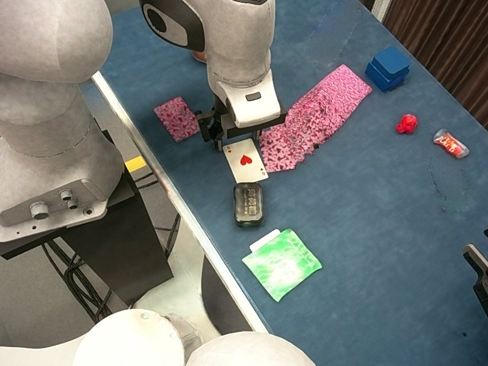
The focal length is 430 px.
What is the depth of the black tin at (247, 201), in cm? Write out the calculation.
Actual size ≈ 7.6 cm
Edges: (247, 182), (249, 227)
Apparent size = sqrt((249 - 247)^2 + (227 - 182)^2) = 45 px
Distance from the camera = focal length * actual size / apparent size = 430 * 7.6 / 45 = 72.6 cm
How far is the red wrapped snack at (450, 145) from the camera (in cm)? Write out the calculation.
Actual size ≈ 7.0 cm
Edges: (436, 132), (463, 156)
Apparent size = sqrt((463 - 436)^2 + (156 - 132)^2) = 36 px
Distance from the camera = focal length * actual size / apparent size = 430 * 7.0 / 36 = 83.6 cm
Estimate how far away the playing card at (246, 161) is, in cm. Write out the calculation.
Actual size ≈ 5.7 cm
Edges: (230, 168), (259, 156)
Apparent size = sqrt((259 - 230)^2 + (168 - 156)^2) = 31 px
Distance from the camera = focal length * actual size / apparent size = 430 * 5.7 / 31 = 79.1 cm
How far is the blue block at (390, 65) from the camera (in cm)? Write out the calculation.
Actual size ≈ 8.0 cm
Edges: (373, 83), (402, 54)
Apparent size = sqrt((402 - 373)^2 + (83 - 54)^2) = 41 px
Distance from the camera = focal length * actual size / apparent size = 430 * 8.0 / 41 = 83.9 cm
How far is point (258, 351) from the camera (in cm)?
27.0
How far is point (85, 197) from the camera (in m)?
0.66
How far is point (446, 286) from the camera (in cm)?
72.1
